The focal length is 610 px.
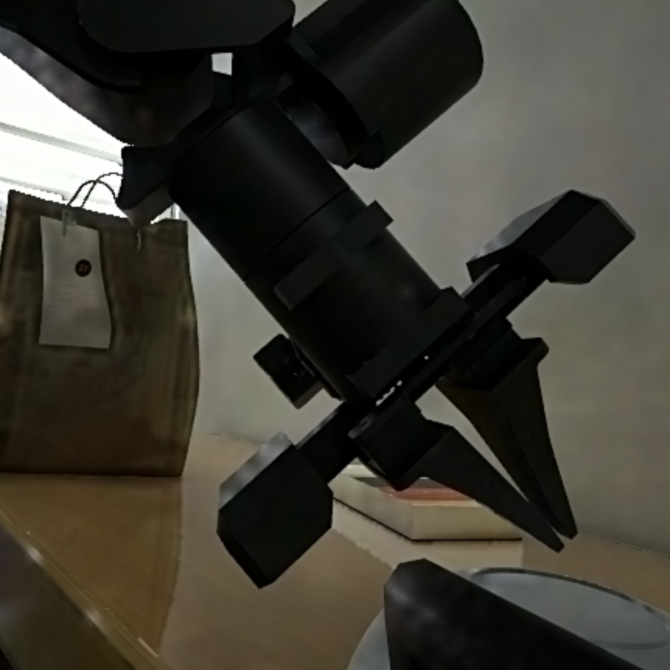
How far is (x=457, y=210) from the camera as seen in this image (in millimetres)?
894

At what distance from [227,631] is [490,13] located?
878 mm

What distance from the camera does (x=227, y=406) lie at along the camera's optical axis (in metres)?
1.275

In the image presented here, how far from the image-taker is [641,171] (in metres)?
0.714

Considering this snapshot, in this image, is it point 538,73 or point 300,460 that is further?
point 538,73

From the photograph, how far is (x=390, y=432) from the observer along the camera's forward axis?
22.3 centimetres

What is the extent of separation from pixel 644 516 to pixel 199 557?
1.555ft

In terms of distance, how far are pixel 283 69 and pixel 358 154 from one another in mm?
48

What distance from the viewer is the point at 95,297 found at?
0.719 meters

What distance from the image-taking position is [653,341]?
693 millimetres

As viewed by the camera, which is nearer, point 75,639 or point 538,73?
point 75,639

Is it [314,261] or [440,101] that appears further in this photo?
[440,101]

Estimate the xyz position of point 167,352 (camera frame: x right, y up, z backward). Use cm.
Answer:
(-20.6, -2.0, -73.9)

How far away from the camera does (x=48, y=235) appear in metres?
0.699

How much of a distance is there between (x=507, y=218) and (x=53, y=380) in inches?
24.22

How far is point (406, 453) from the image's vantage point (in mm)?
223

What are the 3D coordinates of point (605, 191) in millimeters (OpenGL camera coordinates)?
(318, 171, -742)

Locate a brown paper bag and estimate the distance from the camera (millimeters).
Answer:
(69, 317), 703 millimeters
